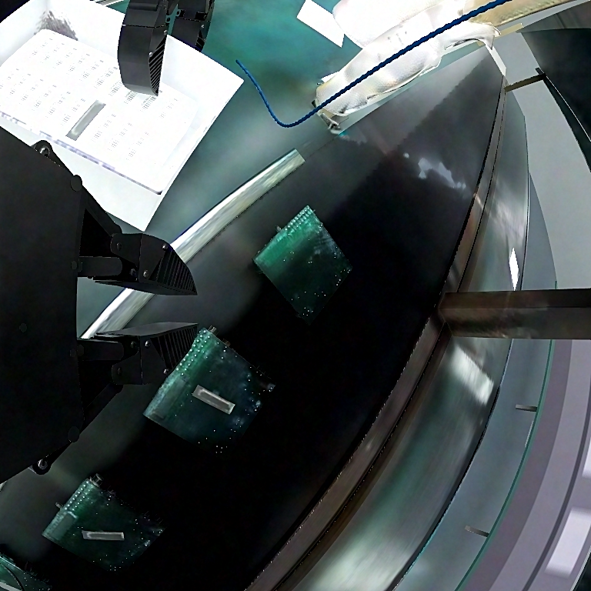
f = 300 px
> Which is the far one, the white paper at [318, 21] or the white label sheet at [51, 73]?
the white paper
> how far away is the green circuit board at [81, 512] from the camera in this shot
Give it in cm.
16.0 centimeters
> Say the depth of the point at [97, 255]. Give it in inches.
4.0 inches
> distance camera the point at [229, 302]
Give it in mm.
279 millimeters
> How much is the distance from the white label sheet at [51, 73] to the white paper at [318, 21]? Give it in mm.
451 millimeters
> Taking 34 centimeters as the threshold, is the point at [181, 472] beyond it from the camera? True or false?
false
